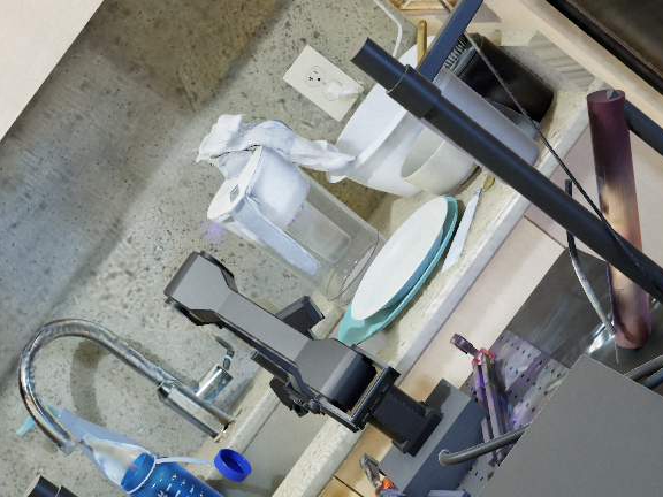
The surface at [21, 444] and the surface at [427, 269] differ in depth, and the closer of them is the surface at [427, 269].
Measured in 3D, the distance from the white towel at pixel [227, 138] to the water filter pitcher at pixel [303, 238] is 0.6ft.
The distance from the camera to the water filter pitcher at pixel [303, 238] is 9.9ft.
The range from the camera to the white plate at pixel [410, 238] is 9.7ft.
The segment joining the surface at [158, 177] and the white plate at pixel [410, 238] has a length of 1.6ft.
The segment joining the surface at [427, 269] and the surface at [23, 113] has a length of 2.6ft.
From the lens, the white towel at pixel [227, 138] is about 9.9ft away.
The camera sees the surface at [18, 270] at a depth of 10.5ft.
